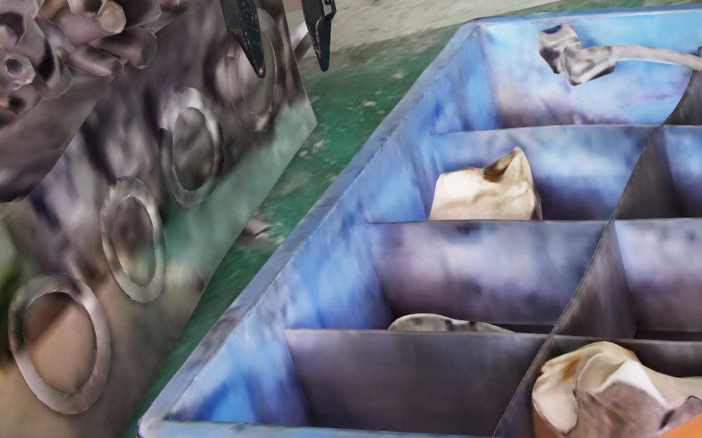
What's the camera depth reading for the pale grey connector seen at [557, 41], in millimetres?

885

How far is the surface at [468, 88] located from the pale grey connector seen at [557, 41], in millimetres?

74

Who's closer to the camera, the surface at [352, 434] or the surface at [619, 317]?

surface at [352, 434]

How much more depth does the surface at [674, 136] have than the surface at [149, 413], in millimetres?

159

From where this photo was taken, how far away is the surface at [474, 416], in millimetres?

709

As seen in the photo, which lies farther from the camera: the surface at [88, 389] or the surface at [468, 88]?

surface at [468, 88]

Between the surface at [474, 416] and the surface at [88, 389], what's the distance, in millimetres?

231

